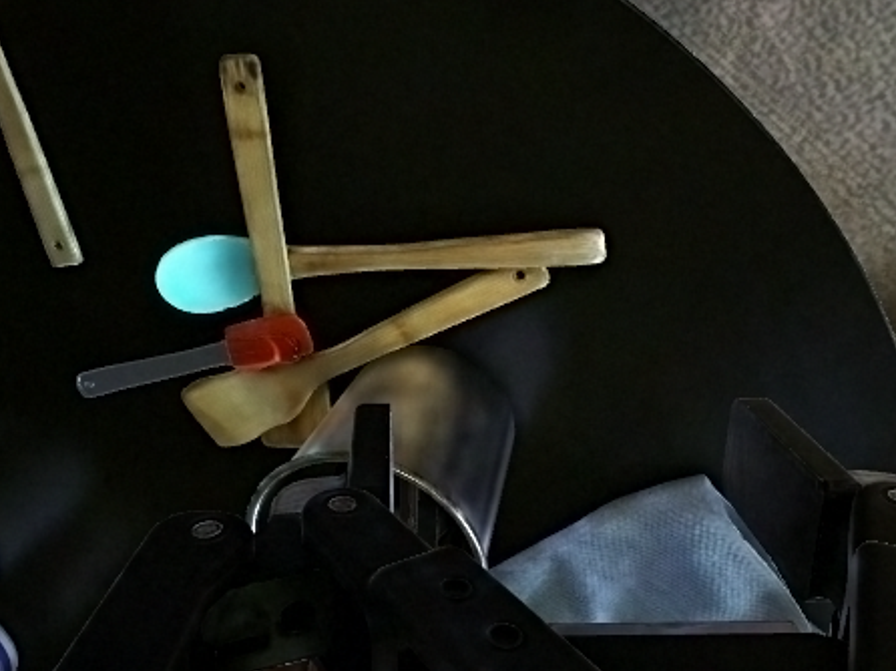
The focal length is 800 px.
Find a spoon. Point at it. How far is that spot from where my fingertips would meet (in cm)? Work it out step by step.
Where the fingertips would meet: at (554, 434), depth ≈ 16.7 cm
Spoon: at (591, 252), depth ≈ 47.7 cm
Ahead = object depth - fingertip depth = 47.7 - 16.7 = 31.0 cm
Right of the fingertips ≈ 8.2 cm
Down from the fingertips ≈ -7.2 cm
Distance = √(ahead² + right² + down²) = √(31.0² + 8.2² + (-7.2)²) = 32.9 cm
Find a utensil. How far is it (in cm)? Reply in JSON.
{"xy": [286, 336], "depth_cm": 56.2}
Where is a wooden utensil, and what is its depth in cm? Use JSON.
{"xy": [288, 390], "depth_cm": 59.4}
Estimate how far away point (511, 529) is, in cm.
61.0
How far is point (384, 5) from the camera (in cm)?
47.7
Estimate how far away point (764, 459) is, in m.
0.14
